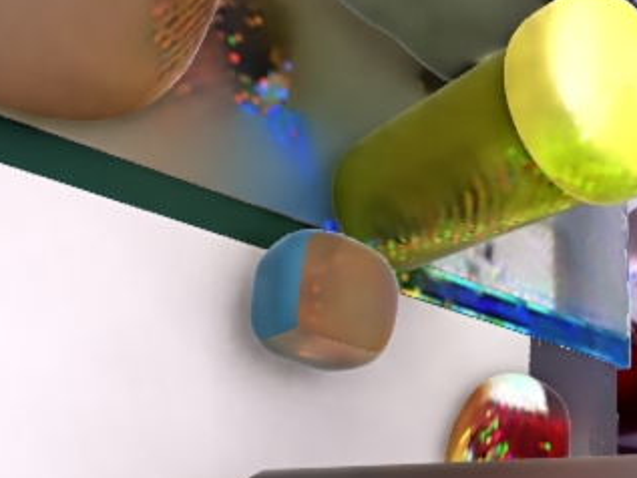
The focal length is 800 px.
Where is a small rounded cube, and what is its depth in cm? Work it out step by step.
Pixel: (334, 298)
Endpoints: (251, 285), (397, 315)
Size in the image = sqrt((397 - 251)^2 + (315 - 285)^2) = 149 px
Physical size: about 5.8 cm
Distance from the camera = focal length * physical size / size in the image = 800 * 5.8 / 149 = 31.1 cm
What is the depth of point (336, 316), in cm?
29.2
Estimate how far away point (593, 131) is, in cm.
26.0
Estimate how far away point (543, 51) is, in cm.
26.1
